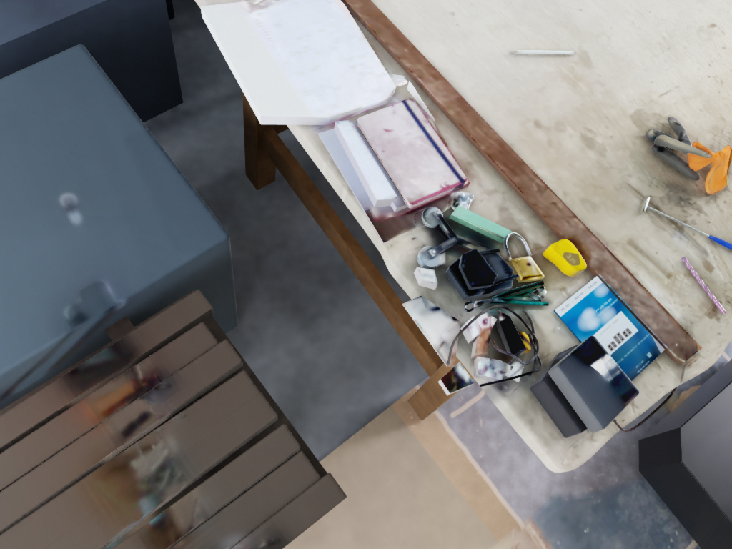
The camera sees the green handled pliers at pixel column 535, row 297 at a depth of one hundred seventeen centimetres.
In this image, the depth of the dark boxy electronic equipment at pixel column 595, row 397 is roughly one hundred one centimetres.
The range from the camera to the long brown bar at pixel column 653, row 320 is one hundred eighteen centimetres.
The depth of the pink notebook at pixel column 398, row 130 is one hundred twenty-four centimetres.
